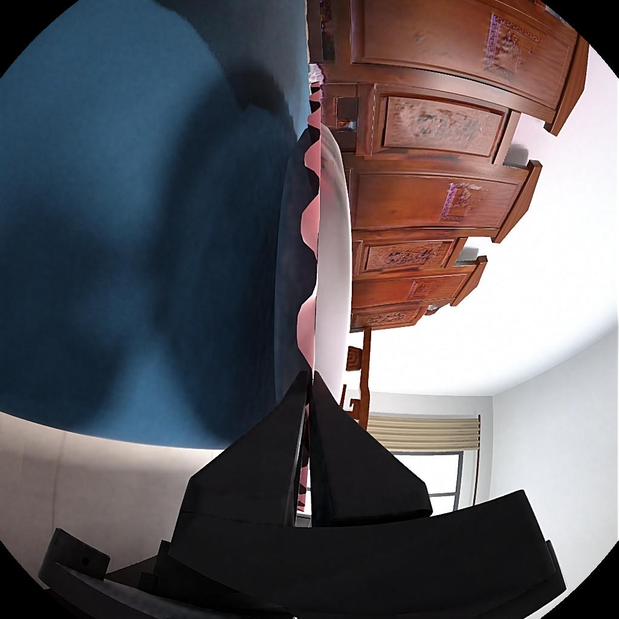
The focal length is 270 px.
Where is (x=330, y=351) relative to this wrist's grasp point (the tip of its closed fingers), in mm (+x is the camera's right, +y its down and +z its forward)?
(10, -12, 11)

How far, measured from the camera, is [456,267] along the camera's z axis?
90.5 centimetres

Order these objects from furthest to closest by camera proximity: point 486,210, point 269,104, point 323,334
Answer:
point 486,210 > point 269,104 > point 323,334

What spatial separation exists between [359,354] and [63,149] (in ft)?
4.183

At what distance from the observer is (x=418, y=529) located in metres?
0.032

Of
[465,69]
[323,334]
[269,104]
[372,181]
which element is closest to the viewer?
[323,334]

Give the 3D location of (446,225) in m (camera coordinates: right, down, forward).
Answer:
(0.418, -0.257, 0.710)

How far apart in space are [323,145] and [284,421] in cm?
14.7

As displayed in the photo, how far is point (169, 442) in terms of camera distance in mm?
131

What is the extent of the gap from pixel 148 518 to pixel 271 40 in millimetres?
1082

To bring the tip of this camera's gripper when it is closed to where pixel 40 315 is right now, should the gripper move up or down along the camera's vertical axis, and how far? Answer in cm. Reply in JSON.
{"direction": "up", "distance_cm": 3.0}

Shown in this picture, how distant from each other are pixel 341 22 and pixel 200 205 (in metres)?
0.450

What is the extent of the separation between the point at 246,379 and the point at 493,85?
27.97 inches

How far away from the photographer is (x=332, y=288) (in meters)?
0.122

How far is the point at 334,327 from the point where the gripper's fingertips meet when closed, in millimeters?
29

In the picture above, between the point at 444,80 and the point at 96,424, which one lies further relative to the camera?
the point at 444,80

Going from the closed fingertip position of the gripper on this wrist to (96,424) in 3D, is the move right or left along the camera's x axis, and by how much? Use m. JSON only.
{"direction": "left", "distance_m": 0.084}

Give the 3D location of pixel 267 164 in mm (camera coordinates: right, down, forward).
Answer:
(-42, -145, 237)

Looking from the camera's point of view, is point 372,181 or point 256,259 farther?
point 372,181

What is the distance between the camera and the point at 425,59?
0.998 ft

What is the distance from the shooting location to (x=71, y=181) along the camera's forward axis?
0.052 metres

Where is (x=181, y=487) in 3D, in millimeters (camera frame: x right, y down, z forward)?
(-469, 653, 744)

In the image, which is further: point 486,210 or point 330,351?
point 486,210

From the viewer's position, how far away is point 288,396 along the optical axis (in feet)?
0.271

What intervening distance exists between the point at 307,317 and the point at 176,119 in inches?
4.51

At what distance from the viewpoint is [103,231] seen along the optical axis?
0.072 m

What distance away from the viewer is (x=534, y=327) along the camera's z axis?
1320mm
